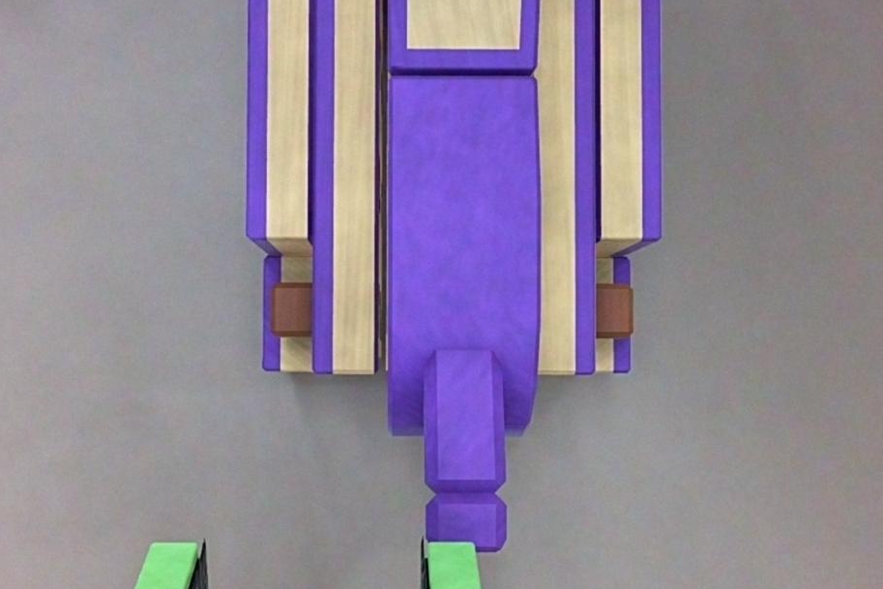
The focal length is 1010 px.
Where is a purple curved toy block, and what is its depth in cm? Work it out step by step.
Location: (450, 300)
Edges: (387, 313), (540, 313)
Size in the image = 540 - 387 = 153 px
Actual size ~ 3.1 cm
Distance from the camera = focal length * actual size / size in the image = 1010 * 3.1 / 153 = 20.5 cm
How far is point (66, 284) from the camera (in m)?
0.337
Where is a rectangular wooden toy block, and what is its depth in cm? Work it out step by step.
Location: (632, 187)
Edges: (594, 103), (661, 103)
Size in the image = 661 - 594 = 67 px
Actual size ~ 1.6 cm
Distance from the camera = focal length * actual size / size in the image = 1010 * 1.6 / 67 = 24.1 cm
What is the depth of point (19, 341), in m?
0.336
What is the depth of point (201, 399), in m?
0.335
